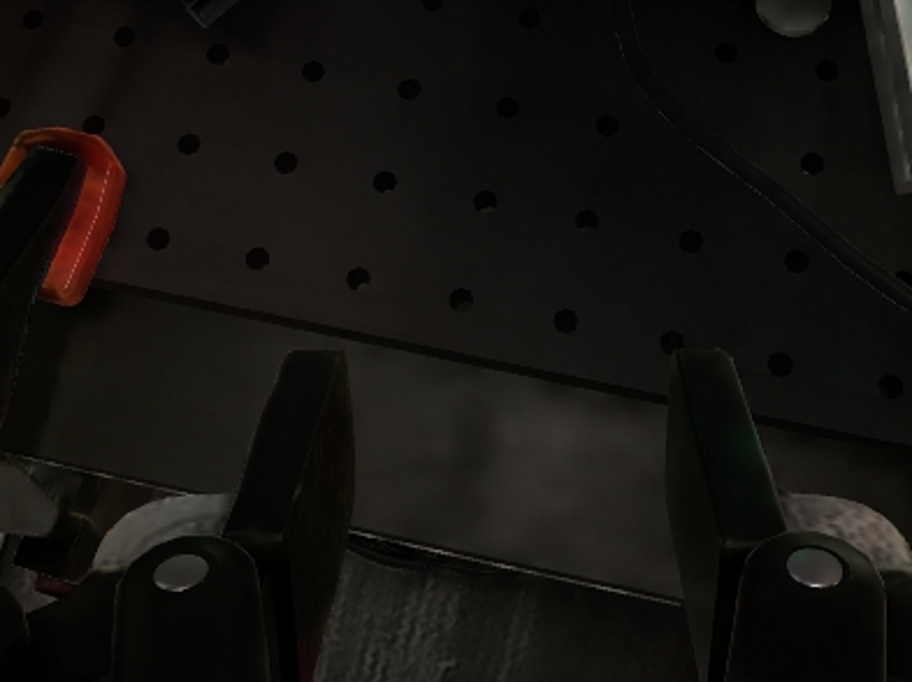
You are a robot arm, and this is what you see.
The gap between the jaw tips and the spot at pixel (226, 228) is about 16.4 centimetres.
The distance separating the spot at pixel (483, 284) from the fingertips is 14.0 centimetres.
The sideways correction needed to align the end effector with the spot at pixel (61, 339) is 11.4 centimetres left.
